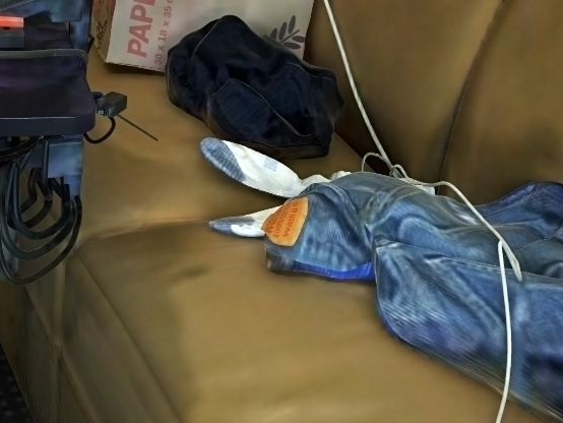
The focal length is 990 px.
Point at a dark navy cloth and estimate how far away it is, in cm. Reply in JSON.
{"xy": [239, 101], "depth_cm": 134.3}
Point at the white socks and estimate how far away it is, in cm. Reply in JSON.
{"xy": [270, 170], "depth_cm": 132.1}
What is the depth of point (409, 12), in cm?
136.8
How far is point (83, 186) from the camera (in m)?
1.227
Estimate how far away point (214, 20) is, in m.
1.426
